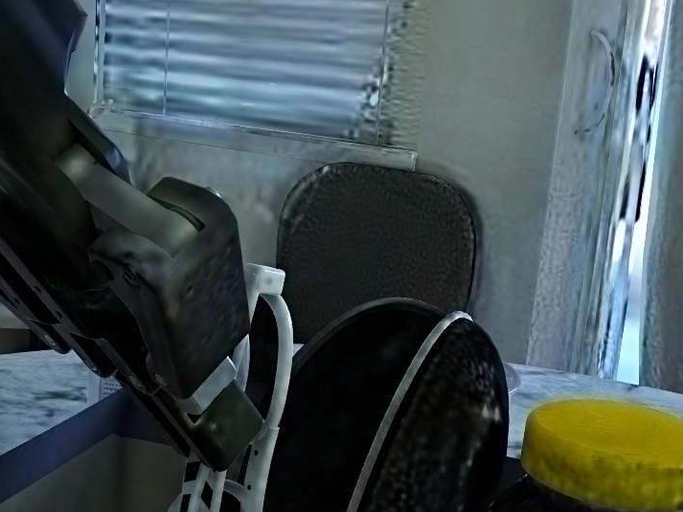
Let me know the depth of the surface at x=36, y=67. Tell me briefly. Close to 22.8 cm.
Depth of the surface at x=120, y=362 from the viewer? Tell me briefly. About 27.9 cm from the camera.
Range to the surface at x=67, y=192? Tell me briefly. Estimated at 23.2 cm.
Using depth, how far is the surface at x=327, y=243 from the surface at x=36, y=67? Tell me briefly. Just about 182.7 cm.
Let me know whether the surface at x=362, y=449 is farther from the camera than 85 cm. no
distance camera the surface at x=327, y=243
Tell me briefly. Roughly 205.5 cm from the viewpoint.
Which of these two is further from the camera: the surface at x=387, y=345, the surface at x=193, y=470? Answer in a sentence. The surface at x=387, y=345, it's more distant.
